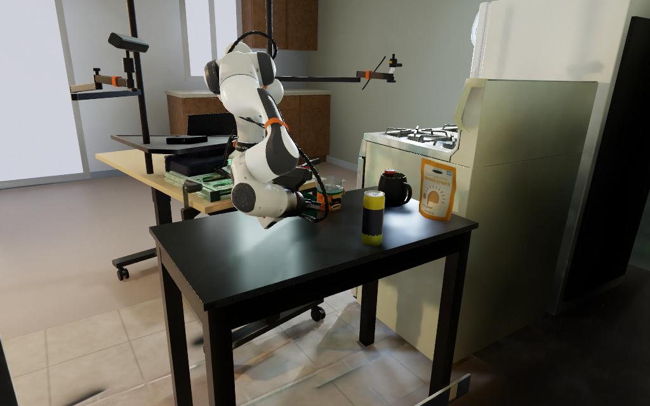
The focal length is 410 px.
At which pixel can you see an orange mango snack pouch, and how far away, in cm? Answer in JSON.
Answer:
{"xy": [439, 199], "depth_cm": 132.1}

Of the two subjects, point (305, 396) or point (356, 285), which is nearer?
point (356, 285)

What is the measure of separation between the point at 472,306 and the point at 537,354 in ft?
1.44

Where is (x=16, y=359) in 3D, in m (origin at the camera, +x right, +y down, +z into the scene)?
(-1.305, 0.661, 1.742)

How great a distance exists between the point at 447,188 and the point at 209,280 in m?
0.78

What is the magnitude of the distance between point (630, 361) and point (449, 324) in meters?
1.03

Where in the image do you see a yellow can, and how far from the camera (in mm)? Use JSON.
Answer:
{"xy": [375, 220], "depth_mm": 1106}

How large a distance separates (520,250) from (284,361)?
3.695 feet

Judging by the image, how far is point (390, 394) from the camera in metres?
1.60

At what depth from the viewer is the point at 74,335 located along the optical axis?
6.244 ft

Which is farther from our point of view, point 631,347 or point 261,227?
point 631,347

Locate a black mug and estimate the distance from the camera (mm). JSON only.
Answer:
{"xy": [397, 193], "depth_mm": 1421}

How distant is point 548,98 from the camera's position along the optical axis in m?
1.58

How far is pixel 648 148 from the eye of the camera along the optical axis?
6.884 ft

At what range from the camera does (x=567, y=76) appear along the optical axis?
1.90m

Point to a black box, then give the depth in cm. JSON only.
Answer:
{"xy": [188, 141], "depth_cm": 178.3}

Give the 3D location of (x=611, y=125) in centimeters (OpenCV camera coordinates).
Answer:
(127.5, -34.3, 183.2)

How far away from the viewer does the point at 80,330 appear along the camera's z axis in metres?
1.94

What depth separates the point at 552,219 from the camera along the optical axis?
73.80 inches

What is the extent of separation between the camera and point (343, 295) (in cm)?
227.9

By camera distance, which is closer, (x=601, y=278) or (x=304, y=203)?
(x=304, y=203)
